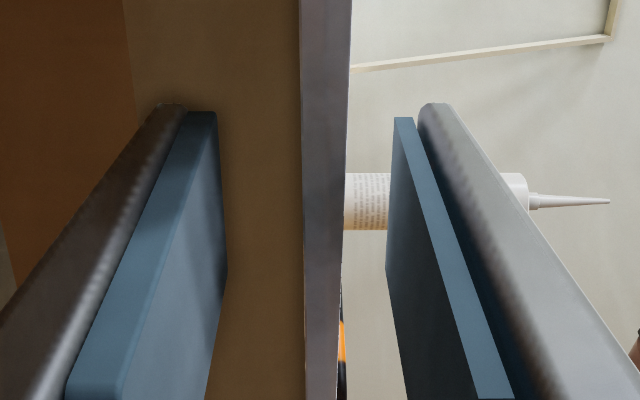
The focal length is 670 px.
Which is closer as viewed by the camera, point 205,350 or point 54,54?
point 205,350

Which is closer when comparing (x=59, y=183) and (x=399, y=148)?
(x=399, y=148)

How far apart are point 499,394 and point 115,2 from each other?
0.587 feet

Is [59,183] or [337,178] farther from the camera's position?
[59,183]

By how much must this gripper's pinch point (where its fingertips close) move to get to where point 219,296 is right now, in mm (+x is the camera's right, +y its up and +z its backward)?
(-9, -11, 4)

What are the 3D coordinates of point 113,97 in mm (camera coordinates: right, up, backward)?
(-62, 31, -201)

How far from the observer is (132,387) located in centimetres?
3.8

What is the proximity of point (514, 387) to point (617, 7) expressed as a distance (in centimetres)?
121.9

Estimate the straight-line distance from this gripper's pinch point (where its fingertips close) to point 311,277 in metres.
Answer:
0.011

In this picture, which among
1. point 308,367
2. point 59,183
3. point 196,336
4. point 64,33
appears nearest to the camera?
point 196,336

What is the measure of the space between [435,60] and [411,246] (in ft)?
3.369

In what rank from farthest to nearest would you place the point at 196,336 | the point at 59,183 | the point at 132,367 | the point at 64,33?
1. the point at 59,183
2. the point at 64,33
3. the point at 196,336
4. the point at 132,367

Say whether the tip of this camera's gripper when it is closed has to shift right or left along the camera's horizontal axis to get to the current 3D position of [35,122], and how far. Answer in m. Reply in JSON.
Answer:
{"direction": "left", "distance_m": 0.085}

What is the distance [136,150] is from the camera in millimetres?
62

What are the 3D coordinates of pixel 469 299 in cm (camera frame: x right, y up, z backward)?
(1.0, -0.7, -4.5)

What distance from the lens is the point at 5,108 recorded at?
0.664 feet

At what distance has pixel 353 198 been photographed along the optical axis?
64.1 cm

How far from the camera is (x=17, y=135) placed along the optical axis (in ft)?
0.677

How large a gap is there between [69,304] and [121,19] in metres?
0.166

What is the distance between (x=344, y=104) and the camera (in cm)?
6.4

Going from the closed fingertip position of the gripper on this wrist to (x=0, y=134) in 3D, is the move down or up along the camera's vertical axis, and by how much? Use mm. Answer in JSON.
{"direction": "up", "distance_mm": 19}

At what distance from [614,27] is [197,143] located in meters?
1.211

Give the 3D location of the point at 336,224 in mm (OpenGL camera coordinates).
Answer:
(2, -3, -75)

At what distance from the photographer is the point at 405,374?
65mm

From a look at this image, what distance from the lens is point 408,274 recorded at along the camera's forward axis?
6.3cm

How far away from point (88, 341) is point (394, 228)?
0.134 ft

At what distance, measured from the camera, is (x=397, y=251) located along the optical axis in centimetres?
7.1
